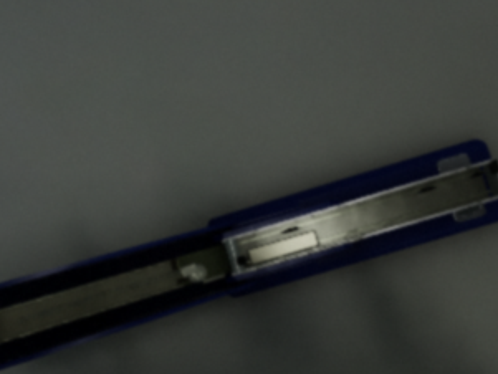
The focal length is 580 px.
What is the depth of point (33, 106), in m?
0.266
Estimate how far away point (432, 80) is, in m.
0.252
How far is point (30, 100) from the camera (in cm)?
26.7
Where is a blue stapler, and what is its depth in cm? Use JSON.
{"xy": [143, 280], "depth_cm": 22.3}
